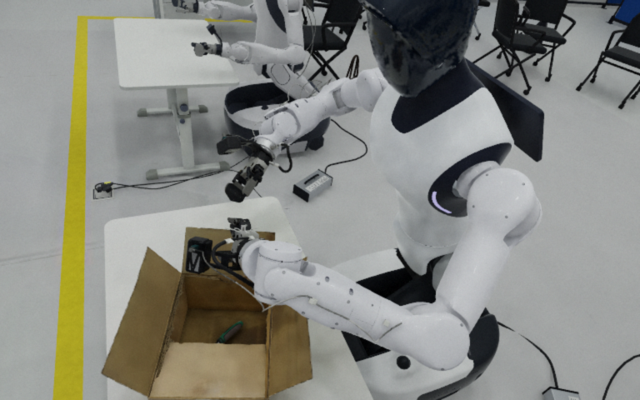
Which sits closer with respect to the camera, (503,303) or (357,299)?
(357,299)

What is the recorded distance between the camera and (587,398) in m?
1.728

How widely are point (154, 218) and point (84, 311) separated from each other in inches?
28.93

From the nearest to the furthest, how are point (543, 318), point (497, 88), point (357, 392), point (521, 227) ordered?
point (521, 227)
point (497, 88)
point (357, 392)
point (543, 318)

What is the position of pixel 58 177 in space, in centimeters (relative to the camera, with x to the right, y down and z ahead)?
(-154.3, -13.5, 228.8)

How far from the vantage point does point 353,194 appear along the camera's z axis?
2.568m

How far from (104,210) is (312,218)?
1.163 meters

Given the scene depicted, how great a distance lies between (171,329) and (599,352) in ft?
6.792

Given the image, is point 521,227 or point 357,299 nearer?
point 357,299

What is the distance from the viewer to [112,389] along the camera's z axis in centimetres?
89.9

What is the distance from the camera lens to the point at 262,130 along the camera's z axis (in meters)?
1.125

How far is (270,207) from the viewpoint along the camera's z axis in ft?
4.734

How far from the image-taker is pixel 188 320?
3.443 feet

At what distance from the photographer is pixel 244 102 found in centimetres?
281.2

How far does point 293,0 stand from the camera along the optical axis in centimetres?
205.5

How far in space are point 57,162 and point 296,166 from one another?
1.484 metres

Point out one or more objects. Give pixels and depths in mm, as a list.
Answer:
- desk (166, 67): 2110 mm

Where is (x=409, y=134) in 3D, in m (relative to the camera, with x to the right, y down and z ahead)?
(0.189, -0.138, 0.815)
